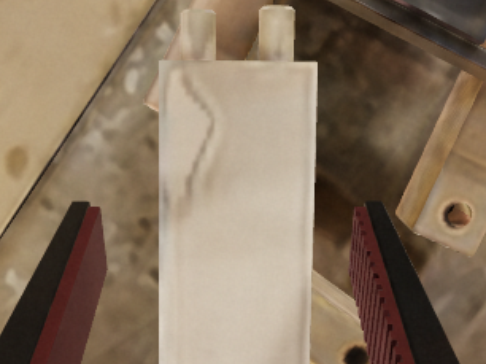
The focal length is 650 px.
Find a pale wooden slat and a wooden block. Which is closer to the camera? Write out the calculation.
Pale wooden slat: pixel (232, 147), depth: about 17.9 cm
Wooden block: pixel (451, 186), depth: about 23.5 cm
Compare the depths: 17.9 < 23.5
Closer to the camera: pale wooden slat
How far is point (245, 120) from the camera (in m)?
0.178
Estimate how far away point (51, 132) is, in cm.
26.0
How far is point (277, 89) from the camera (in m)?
0.177
